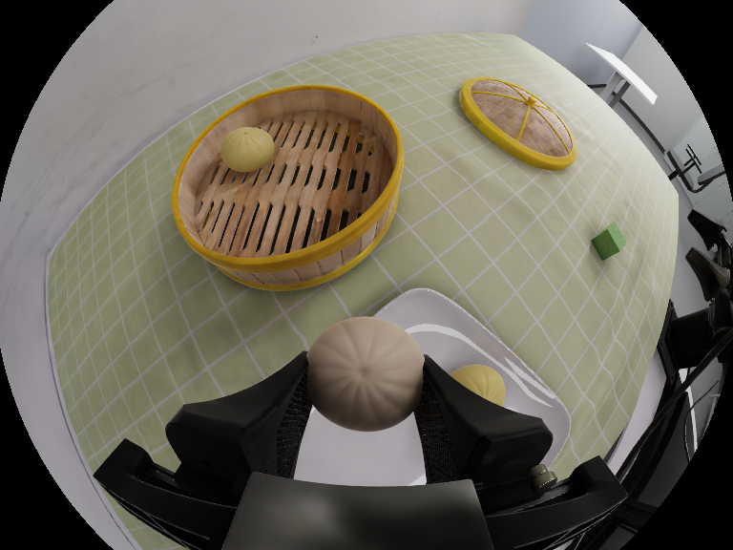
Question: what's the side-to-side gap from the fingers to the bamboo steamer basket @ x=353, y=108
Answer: 16 millimetres to the left

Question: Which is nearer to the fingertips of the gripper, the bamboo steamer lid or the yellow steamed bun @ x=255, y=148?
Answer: The yellow steamed bun

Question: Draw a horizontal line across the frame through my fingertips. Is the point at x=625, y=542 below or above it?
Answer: Below

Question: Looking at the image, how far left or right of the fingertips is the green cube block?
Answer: 308 millimetres to the right

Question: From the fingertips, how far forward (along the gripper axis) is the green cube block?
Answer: 134 millimetres

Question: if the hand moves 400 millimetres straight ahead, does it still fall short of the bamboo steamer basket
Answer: No

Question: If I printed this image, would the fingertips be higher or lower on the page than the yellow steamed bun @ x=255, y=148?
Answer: Lower

